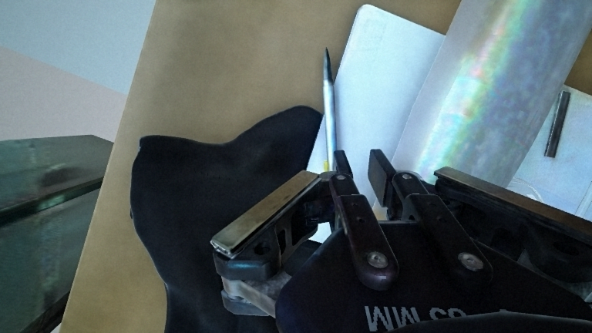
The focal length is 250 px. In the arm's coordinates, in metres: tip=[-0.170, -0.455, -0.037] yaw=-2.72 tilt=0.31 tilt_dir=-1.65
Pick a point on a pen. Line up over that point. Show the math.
Pen: pixel (330, 123)
Spot straight below the gripper: (338, 154)
Error right in the picture ≈ -0.009 m
Error up in the picture ≈ 0.027 m
Picture right, in the arm's axes = (cos(yaw), sin(yaw)) = (cos(-2.72), sin(-2.72)) = (-0.912, -0.409)
Picture up, in the arm's axes = (-sin(yaw), cos(yaw)) = (0.409, -0.912)
Move = error right × picture right + error up × picture up = -0.009 × (-0.912, -0.409) + 0.027 × (0.409, -0.912) = (0.019, -0.021) m
Target = tip + move = (-0.170, -0.455) + (0.019, -0.021) = (-0.151, -0.476) m
Distance to move = √(0.019² + (-0.021)²) = 0.028 m
Lined up before the move (within 0.02 m)? 0.028 ≥ 0.02, so no
